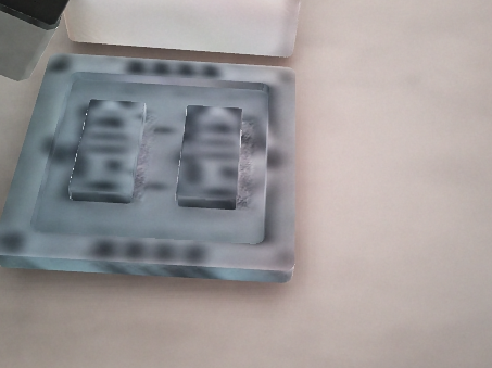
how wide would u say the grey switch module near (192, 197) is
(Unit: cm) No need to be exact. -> 8 centimetres
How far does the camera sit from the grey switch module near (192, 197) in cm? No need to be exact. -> 24 centimetres
